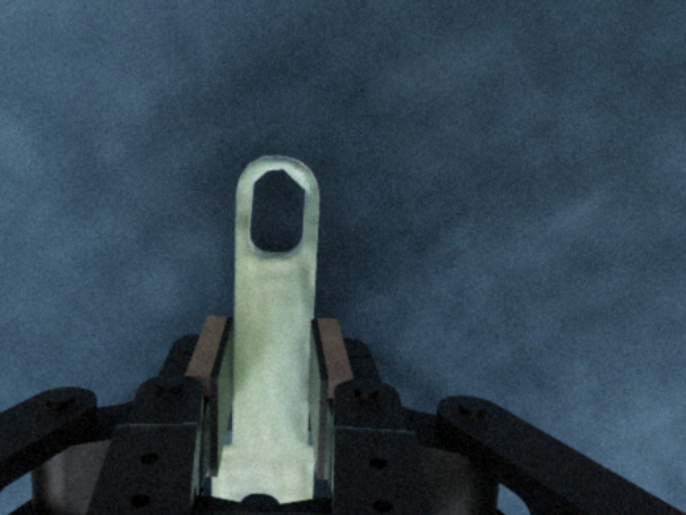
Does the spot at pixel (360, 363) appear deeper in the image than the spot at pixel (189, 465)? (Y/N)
Y
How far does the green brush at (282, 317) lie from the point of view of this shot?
6.1 inches
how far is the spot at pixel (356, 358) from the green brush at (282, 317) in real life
0.9 inches
